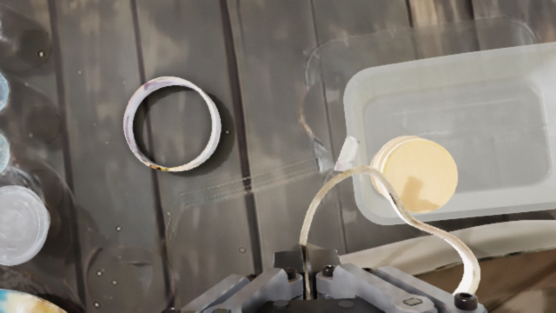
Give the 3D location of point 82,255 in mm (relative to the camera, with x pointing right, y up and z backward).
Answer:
(-180, -91, -414)

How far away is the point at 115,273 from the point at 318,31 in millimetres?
284

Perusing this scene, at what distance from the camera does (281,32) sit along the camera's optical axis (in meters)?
0.40

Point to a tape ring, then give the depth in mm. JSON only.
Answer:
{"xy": [148, 86], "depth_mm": 396}

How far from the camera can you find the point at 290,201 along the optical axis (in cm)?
39.3

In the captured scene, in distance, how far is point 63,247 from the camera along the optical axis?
0.42m

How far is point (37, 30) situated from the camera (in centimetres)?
42.9

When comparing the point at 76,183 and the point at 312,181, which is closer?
the point at 312,181

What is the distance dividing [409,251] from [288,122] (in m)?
0.15

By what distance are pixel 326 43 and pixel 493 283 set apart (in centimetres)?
24.4

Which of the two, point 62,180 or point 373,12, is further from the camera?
point 62,180

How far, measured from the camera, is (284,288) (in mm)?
153

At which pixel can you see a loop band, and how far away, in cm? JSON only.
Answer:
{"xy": [351, 145], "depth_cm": 22.8}

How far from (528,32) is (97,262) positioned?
426 mm

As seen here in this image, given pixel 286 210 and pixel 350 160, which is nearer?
pixel 350 160

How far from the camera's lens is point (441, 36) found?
1.255 feet

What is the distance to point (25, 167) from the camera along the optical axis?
16.72 inches

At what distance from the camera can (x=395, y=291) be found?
129mm

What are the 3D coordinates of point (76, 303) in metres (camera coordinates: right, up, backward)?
(-0.186, -0.135, -0.413)
